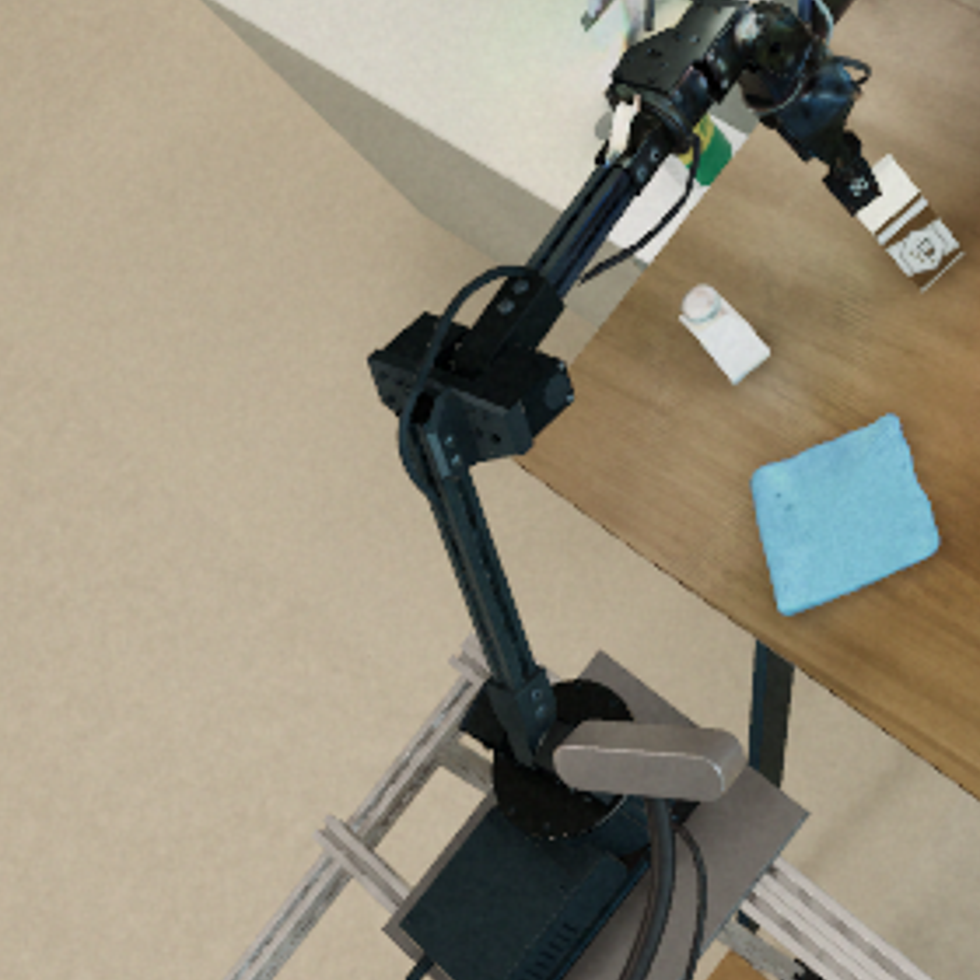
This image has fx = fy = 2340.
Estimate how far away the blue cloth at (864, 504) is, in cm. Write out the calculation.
Actual size ≈ 10.8 cm
Opposite edges: (763, 545), (919, 483)
Size in the image = sqrt((919 - 763)^2 + (545 - 483)^2) = 168 px
Depth = focal length * actual size / size in the image = 2340 * 10.8 / 168 = 150.4 cm
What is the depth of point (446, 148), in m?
2.218
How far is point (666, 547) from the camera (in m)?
1.561
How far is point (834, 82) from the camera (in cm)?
138.4
